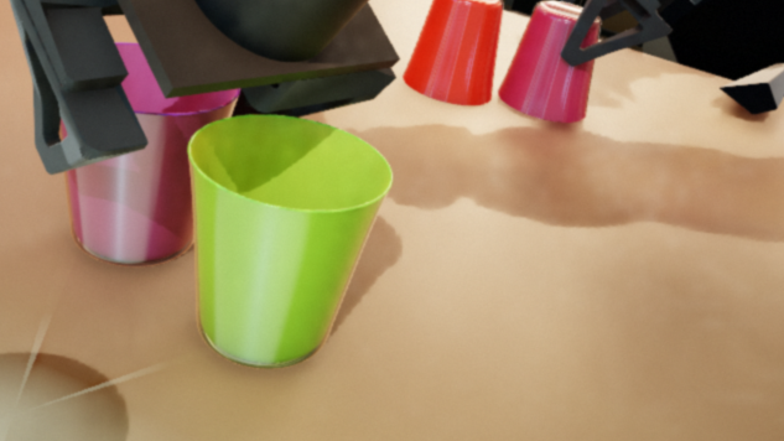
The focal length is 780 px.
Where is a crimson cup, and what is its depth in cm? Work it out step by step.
Location: (527, 84)
Edges: (538, 117), (567, 2)
Apparent span = √((567 − 538)² + (117 − 2)²) = 119 px
True span ≈ 9.9 cm
Depth = focal length × true span / apparent span = 780 × 9.9 / 119 = 64.9 cm
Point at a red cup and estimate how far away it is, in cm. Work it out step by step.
Location: (463, 14)
Edges: (420, 34), (496, 53)
Apparent span = √((496 − 420)² + (53 − 34)²) = 78 px
True span ≈ 6.3 cm
Depth = focal length × true span / apparent span = 780 × 6.3 / 78 = 63.0 cm
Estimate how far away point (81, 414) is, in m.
0.270
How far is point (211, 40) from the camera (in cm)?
24.9
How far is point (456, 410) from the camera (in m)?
0.314
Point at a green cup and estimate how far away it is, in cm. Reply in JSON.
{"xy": [291, 227], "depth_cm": 26.7}
